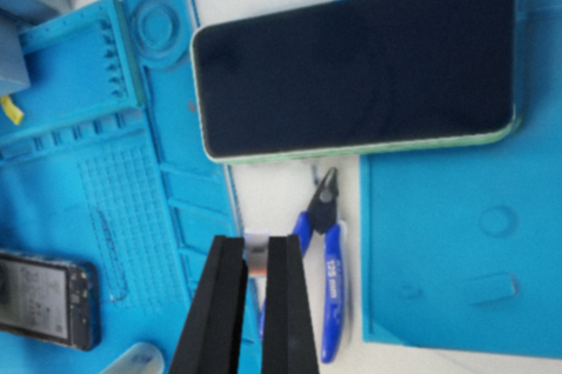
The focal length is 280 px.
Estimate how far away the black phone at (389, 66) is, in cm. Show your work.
Physical span: about 16.3 cm
Opposite edges: (196, 93), (515, 49)
Span in pixels = sqrt((515 - 196)^2 + (93 - 49)^2) = 322 px
Distance = focal length * physical span / span in pixels = 280 * 16.3 / 322 = 14.2 cm
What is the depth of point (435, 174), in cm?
16.6
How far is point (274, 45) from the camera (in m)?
0.15
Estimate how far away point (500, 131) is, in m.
0.14
